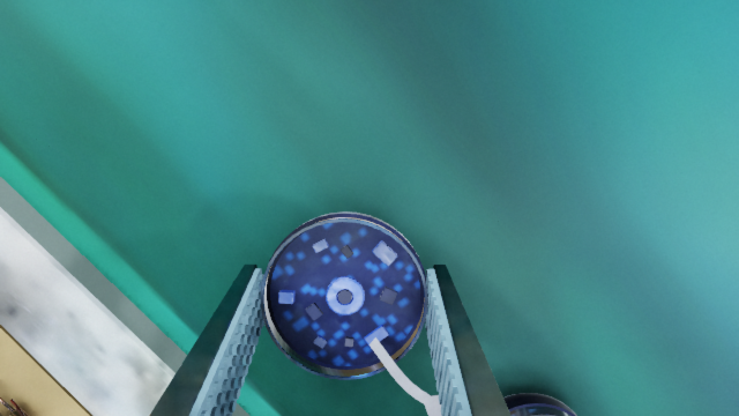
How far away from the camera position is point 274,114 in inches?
6.92

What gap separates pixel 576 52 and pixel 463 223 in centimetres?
10.1

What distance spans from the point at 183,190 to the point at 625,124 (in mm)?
229

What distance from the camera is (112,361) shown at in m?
0.17

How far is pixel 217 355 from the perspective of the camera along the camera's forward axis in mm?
101

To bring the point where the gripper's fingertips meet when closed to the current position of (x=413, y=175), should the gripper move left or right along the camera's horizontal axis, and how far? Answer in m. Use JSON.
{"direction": "right", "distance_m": 0.033}

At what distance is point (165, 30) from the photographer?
0.561 feet

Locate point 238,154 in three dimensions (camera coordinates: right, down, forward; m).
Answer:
(-0.067, -0.028, 0.178)

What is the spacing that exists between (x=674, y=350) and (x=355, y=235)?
194 millimetres

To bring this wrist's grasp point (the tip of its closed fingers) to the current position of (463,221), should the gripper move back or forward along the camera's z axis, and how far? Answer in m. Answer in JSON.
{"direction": "forward", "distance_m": 0.036}

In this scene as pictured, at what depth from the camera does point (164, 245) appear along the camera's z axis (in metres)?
0.18

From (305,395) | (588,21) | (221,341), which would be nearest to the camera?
(221,341)

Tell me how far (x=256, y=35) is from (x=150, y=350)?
16.7 cm

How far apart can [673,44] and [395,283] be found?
0.595 ft

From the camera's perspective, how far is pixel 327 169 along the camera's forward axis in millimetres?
179

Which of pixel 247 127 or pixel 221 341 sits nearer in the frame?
pixel 221 341

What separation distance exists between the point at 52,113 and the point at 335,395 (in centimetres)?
20.9

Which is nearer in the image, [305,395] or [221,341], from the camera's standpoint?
[221,341]

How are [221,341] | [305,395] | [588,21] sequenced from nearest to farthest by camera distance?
[221,341] → [588,21] → [305,395]

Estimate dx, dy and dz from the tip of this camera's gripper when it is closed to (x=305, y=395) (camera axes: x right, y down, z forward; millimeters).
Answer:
(-26, 74, 48)

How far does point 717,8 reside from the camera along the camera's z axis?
0.554 feet

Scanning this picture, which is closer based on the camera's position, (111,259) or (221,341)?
(221,341)

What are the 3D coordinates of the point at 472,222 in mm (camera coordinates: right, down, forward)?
(54, 8, 182)

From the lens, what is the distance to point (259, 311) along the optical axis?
13.2 cm

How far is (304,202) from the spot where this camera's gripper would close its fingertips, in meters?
0.06

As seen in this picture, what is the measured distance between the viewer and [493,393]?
9.0 cm

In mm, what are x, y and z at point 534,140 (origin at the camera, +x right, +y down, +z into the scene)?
(84, -34, 177)
